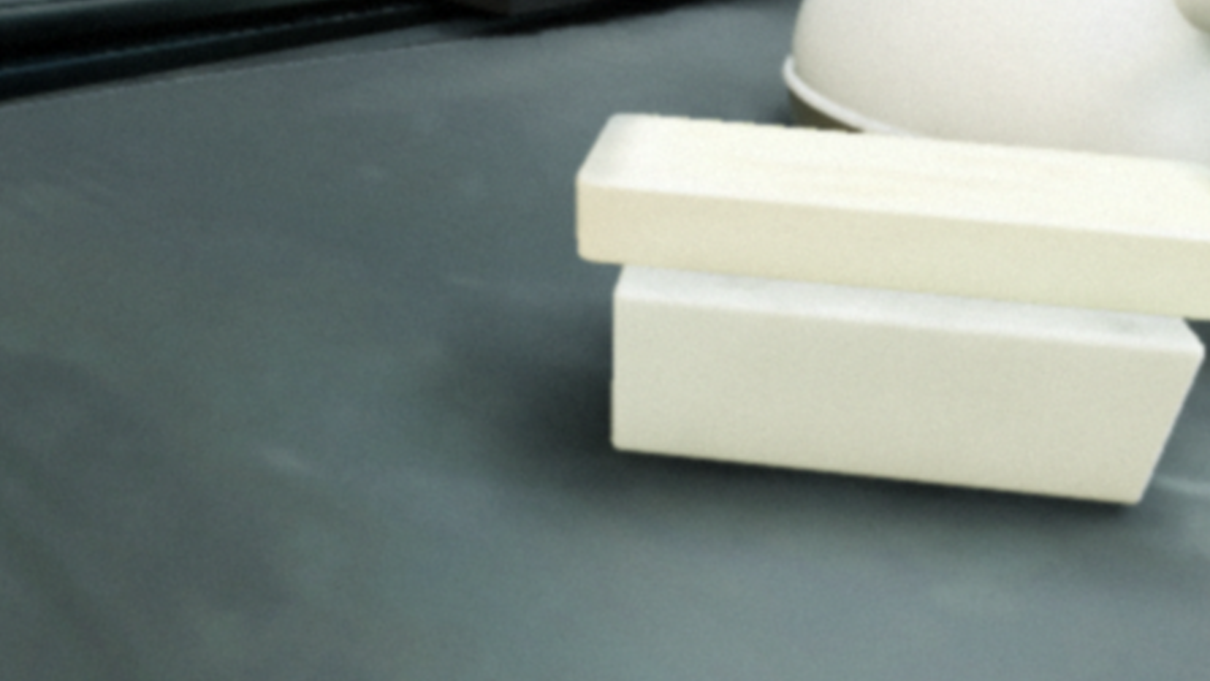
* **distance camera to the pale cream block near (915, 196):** 4 in
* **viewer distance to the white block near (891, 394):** 4 in
